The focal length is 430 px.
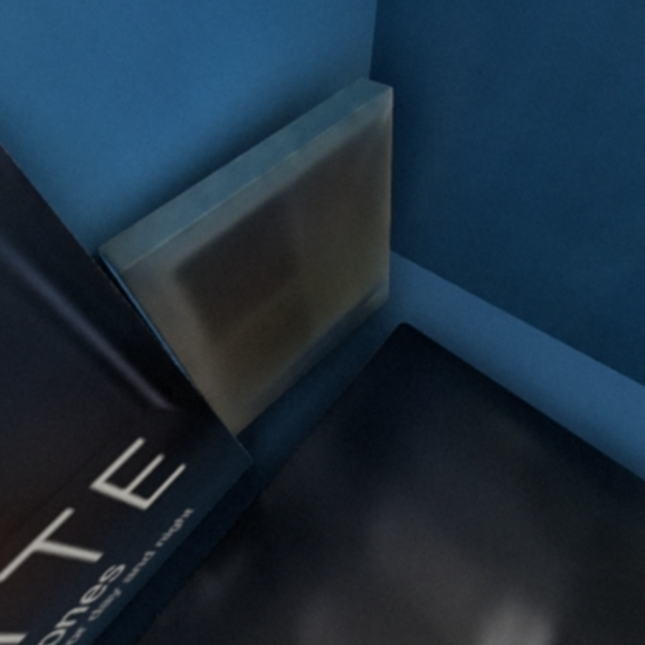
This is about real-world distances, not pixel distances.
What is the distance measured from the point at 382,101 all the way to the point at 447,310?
0.238 ft

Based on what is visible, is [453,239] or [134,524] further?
[453,239]

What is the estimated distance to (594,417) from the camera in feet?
0.393

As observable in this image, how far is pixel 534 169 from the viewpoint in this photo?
3.74 inches

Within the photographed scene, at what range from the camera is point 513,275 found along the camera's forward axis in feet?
0.399

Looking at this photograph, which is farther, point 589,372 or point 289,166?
point 589,372

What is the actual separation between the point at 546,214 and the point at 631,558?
2.66 inches

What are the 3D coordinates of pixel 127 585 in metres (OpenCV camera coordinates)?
(-0.040, 0.052, 0.091)

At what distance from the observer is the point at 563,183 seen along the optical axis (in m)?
0.094

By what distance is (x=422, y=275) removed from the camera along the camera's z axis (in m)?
0.141

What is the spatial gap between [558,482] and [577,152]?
2.59 inches

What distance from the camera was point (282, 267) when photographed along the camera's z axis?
0.280 feet

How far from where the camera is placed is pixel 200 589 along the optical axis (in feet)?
0.277

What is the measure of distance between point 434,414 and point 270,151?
68 millimetres

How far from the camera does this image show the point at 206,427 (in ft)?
0.272

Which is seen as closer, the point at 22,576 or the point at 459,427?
the point at 22,576

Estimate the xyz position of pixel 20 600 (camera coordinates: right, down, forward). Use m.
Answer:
(-0.045, 0.041, 0.066)
